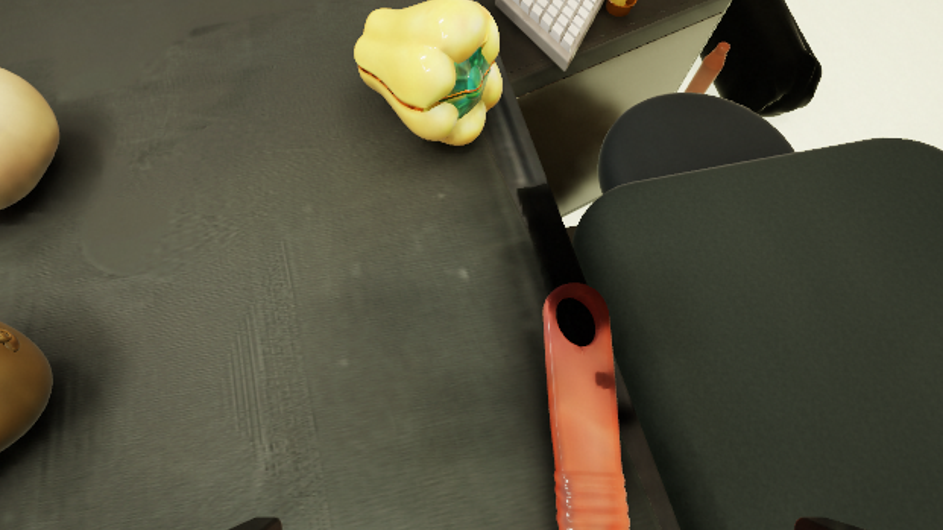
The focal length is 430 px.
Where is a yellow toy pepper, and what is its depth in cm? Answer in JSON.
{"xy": [438, 40], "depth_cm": 14.6}
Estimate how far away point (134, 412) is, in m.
0.14
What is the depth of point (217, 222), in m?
0.17
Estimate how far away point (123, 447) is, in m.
0.14
